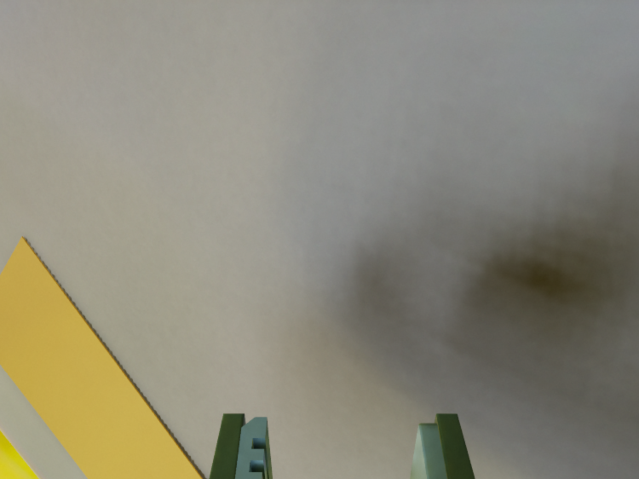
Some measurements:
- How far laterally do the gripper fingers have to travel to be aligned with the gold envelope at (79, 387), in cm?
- 12.8 centimeters to the left, roughly.
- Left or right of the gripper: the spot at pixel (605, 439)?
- Right.
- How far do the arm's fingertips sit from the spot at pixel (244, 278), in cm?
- It's 10.9 centimeters.
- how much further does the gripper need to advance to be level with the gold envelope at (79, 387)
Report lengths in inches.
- 5.4 inches forward.
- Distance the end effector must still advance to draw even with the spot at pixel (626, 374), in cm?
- Roughly 3.6 centimeters ahead of the tips.
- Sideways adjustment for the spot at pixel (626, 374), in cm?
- That's 7.1 centimeters to the right.
